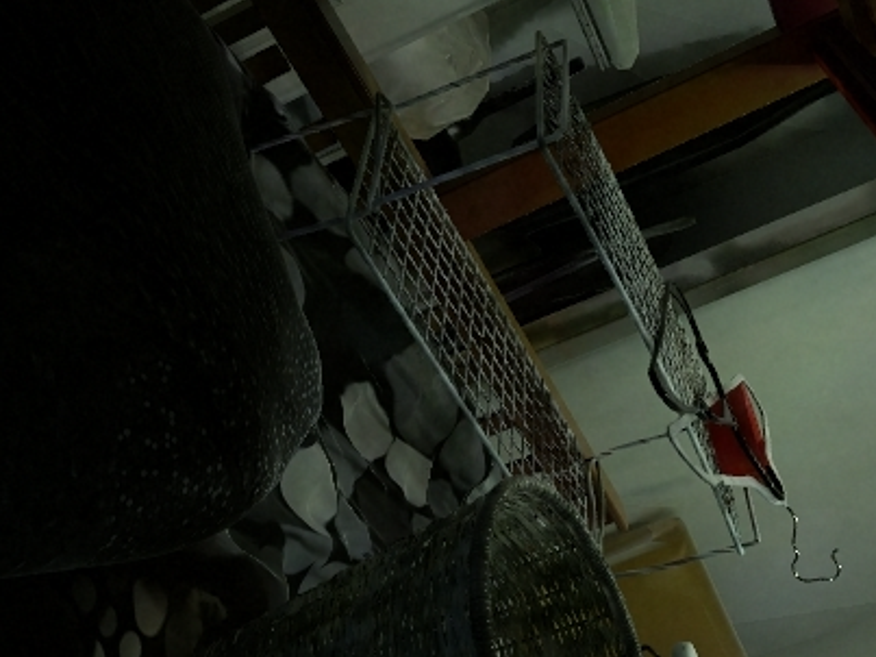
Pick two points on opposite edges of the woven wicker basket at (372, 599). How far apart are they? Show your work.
Real size ≈ 32.8 cm
Opposite edges: (199, 651), (641, 651)
Apparent size = 641 - 199 = 442 px
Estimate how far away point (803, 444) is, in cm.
268.1
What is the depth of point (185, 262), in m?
0.649
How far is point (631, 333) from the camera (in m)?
2.431
